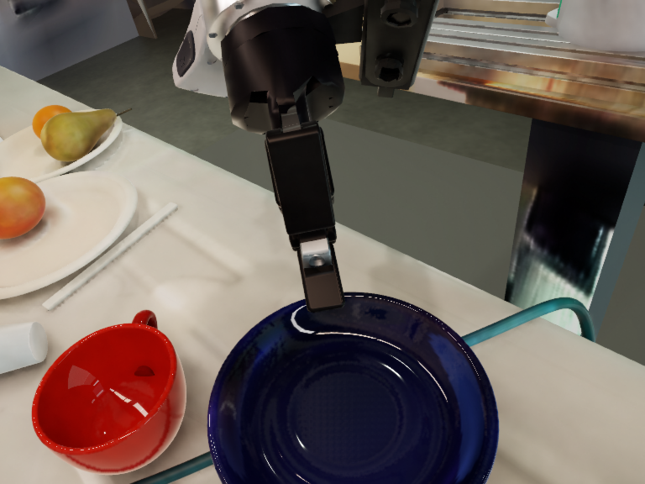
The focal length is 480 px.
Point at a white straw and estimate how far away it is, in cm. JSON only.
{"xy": [161, 214], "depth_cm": 53.6}
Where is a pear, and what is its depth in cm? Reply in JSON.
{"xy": [74, 144], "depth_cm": 66.8}
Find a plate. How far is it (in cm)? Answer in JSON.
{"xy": [96, 207], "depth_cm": 58.7}
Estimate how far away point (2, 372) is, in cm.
39.9
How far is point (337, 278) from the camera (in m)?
0.28
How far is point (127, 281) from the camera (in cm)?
47.0
